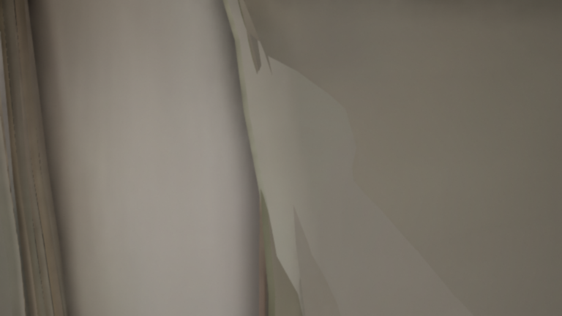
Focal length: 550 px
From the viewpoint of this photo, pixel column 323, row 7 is 0.196 meters away.
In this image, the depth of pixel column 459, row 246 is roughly 0.232 meters.
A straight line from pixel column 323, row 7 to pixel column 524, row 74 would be 0.077 meters long.
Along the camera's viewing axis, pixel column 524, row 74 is 0.200 meters out.
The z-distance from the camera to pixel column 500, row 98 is 0.204 meters.
